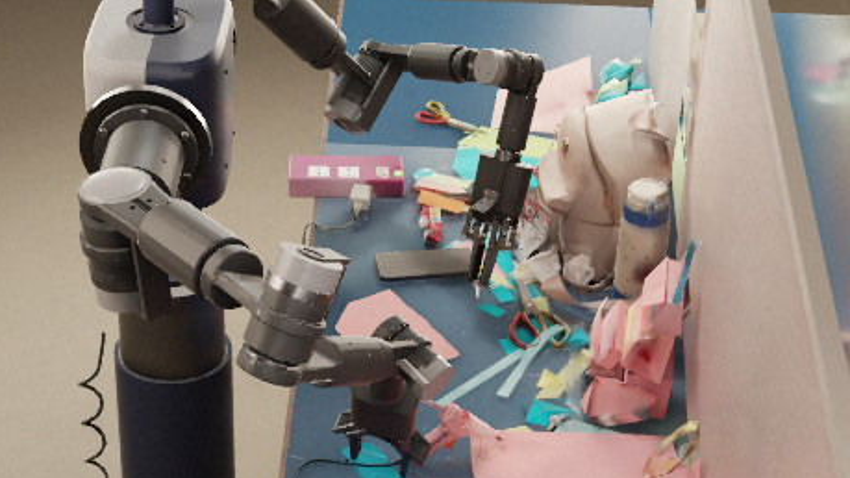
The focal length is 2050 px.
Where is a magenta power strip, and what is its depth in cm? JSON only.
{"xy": [382, 173], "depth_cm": 356.8}
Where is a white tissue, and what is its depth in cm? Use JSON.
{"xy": [539, 269], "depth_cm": 336.2}
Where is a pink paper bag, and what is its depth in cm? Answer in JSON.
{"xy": [652, 352], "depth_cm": 298.9}
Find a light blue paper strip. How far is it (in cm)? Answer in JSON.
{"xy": [450, 397], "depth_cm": 309.2}
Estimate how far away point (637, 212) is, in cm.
318.9
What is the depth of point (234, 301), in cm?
232.2
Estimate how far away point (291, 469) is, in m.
2.940
